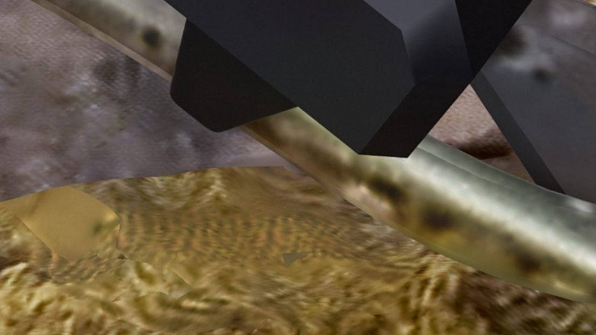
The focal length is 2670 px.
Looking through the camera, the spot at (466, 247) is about 439 millimetres away.
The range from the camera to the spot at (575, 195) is 452 millimetres.
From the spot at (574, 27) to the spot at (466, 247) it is 57 millimetres.
